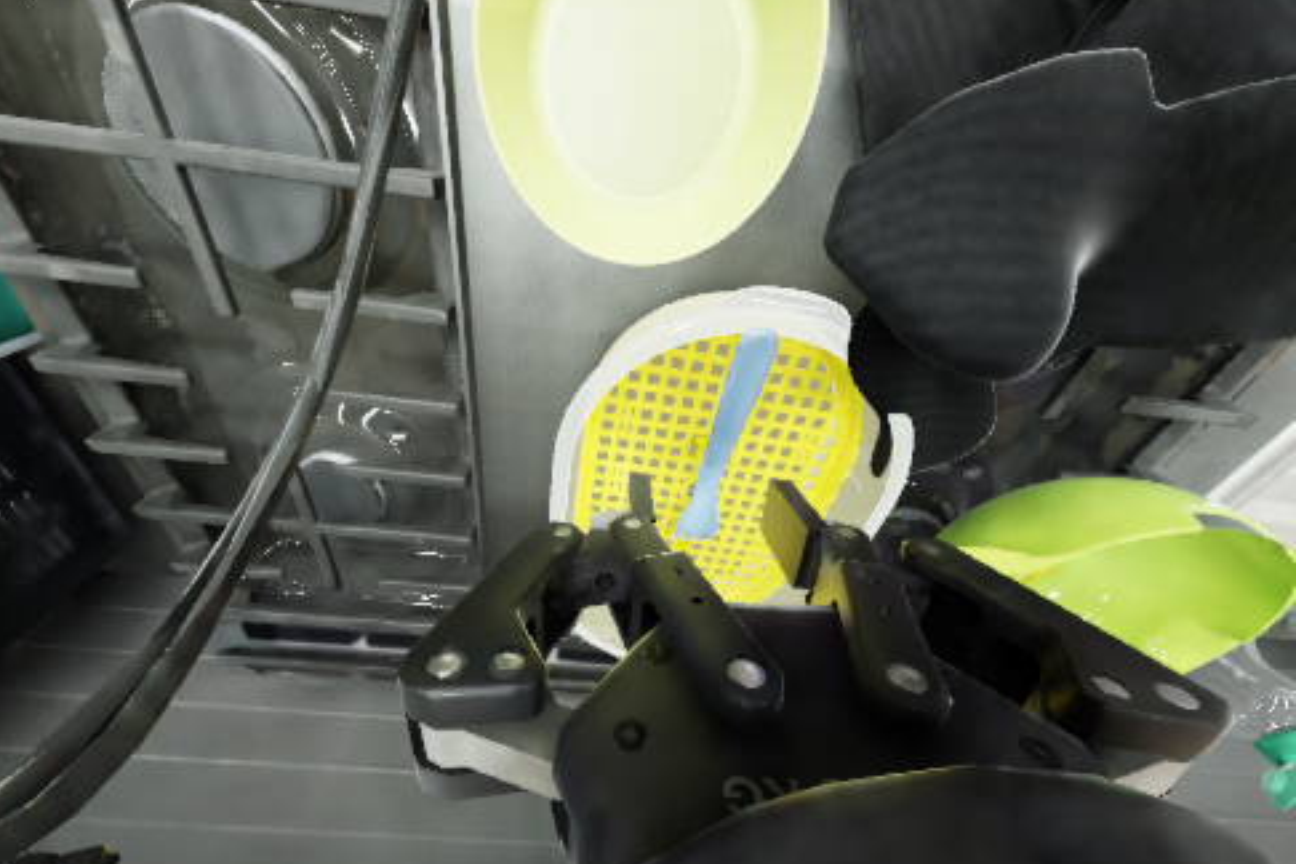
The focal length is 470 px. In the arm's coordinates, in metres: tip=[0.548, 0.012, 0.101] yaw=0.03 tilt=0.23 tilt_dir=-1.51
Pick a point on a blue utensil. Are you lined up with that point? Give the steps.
Blue utensil: pixel (758, 356)
Spot straight below the gripper: (676, 375)
Error right in the picture ≈ 0.026 m
Error up in the picture ≈ 0.033 m
Picture right, in the arm's axes = (cos(yaw), sin(yaw)) = (cos(0.03), sin(0.03)) = (1.000, 0.030)
Picture up, in the arm's axes = (-sin(yaw), cos(yaw)) = (-0.030, 1.000)
Move = error right × picture right + error up × picture up = 0.026 × (1.000, 0.030) + 0.033 × (-0.030, 1.000) = (0.025, 0.034) m
Goal = tip + move = (0.548, 0.012) + (0.025, 0.034) = (0.573, 0.046) m
Distance to move = √(0.025² + 0.034²) = 0.042 m
Lined up (within 0.02 m)? 0.042 ≥ 0.02, so no
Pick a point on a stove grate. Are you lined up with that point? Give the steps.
Stove grate: pixel (158, 145)
Spot straight below the gripper: (676, 375)
Error right in the picture ≈ -0.239 m
Error up in the picture ≈ 0.087 m
Picture right, in the arm's axes = (cos(yaw), sin(yaw)) = (cos(0.03), sin(0.03)) = (1.000, 0.030)
Picture up, in the arm's axes = (-sin(yaw), cos(yaw)) = (-0.030, 1.000)
Move = error right × picture right + error up × picture up = -0.239 × (1.000, 0.030) + 0.087 × (-0.030, 1.000) = (-0.242, 0.080) m
Goal = tip + move = (0.548, 0.012) + (-0.242, 0.080) = (0.306, 0.092) m
Distance to move = √((-0.242)² + 0.080²) = 0.255 m
Lined up (within 0.02 m)? 0.255 ≥ 0.02, so no
